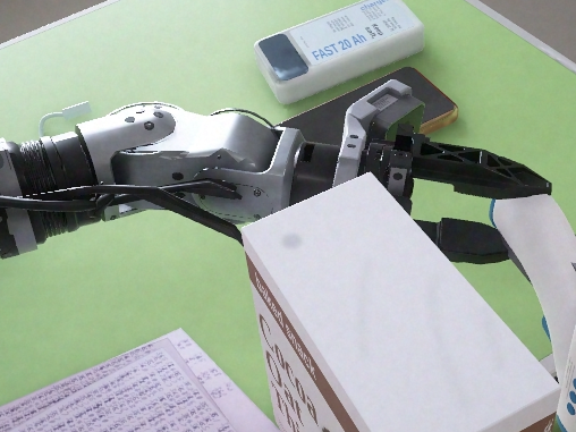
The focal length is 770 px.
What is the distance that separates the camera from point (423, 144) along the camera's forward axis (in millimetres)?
428

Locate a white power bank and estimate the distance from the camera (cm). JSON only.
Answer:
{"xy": [321, 45], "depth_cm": 68.5}

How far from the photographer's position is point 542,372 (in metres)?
0.28

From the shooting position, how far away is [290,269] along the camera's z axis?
330mm

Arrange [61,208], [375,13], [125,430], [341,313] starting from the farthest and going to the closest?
[375,13]
[125,430]
[61,208]
[341,313]

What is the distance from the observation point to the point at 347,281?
322 mm

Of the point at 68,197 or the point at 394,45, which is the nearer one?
the point at 68,197

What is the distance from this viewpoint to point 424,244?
1.092ft

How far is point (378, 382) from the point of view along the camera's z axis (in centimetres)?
28.7

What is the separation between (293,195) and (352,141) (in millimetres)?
45

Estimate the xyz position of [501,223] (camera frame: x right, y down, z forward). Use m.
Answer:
(0.124, 0.005, 0.445)

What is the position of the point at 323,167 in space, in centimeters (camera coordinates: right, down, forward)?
(2.0, -2.7, 43.2)

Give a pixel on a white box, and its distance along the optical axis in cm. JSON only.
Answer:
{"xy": [357, 305], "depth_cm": 31.3}

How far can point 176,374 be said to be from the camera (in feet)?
1.65

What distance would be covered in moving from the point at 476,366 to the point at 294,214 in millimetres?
110

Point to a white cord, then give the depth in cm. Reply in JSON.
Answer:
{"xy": [84, 106], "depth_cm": 69.2}

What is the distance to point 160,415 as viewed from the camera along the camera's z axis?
48.3 centimetres

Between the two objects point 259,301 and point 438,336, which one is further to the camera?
point 259,301

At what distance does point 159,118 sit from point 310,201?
0.14m

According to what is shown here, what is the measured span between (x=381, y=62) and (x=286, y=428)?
14.41 inches
